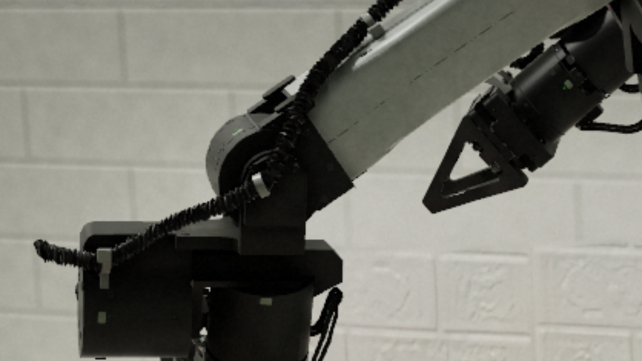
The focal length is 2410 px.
Camera-to-spot at pixel 509,42 range?
=> 1.29 m
Could you work out the distance between the spot at pixel 126,232 and the spot at pixel 522,9?
=> 0.24 m
What's the z-distance of the spot at pixel 143,243 from the camera?
=> 1.27 m
depth from camera for the spot at pixel 452,0
=> 1.29 m
Is it more than 0.5 m from the camera to the spot at pixel 126,232? Write 1 for yes and 0 for no.
=> 1
Check whether the distance from the camera to the spot at pixel 221,255 is below 3 m. Write 1 for yes and 0 for no.
=> 1
